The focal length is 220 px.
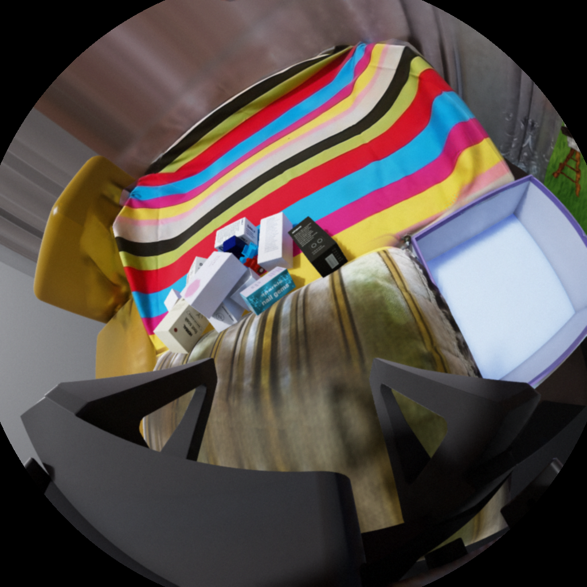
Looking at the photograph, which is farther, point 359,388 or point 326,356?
point 326,356

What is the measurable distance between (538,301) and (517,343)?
9.5 cm

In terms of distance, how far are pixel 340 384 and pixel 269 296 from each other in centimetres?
15.7

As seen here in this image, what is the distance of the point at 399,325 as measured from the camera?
173 mm

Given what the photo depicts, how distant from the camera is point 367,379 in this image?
15.3cm

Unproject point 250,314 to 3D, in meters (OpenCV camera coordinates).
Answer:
(-0.060, 0.030, 0.308)

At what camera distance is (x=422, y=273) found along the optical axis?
0.776ft

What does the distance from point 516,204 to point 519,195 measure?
0.034 metres

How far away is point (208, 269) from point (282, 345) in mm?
155

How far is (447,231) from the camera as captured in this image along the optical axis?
270 millimetres

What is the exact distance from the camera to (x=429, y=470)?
0.143ft

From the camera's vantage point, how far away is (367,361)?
0.531ft

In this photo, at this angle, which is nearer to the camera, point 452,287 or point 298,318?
point 298,318

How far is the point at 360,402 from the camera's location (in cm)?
14.7

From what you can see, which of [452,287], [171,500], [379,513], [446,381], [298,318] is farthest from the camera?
[452,287]

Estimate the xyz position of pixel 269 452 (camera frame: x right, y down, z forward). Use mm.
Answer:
(-21, 139, 157)

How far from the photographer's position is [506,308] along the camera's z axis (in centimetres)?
25.0
